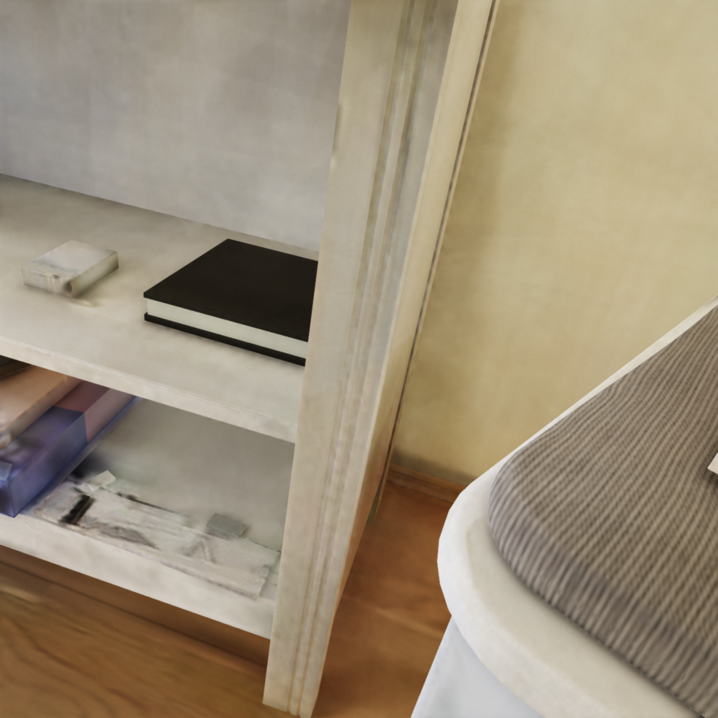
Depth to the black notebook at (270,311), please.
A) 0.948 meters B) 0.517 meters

B

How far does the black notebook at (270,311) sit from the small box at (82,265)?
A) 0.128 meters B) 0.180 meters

B

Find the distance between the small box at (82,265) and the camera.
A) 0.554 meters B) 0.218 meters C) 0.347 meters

A

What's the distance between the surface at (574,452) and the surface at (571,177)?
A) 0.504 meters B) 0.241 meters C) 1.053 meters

A

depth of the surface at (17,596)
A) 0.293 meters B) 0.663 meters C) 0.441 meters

B

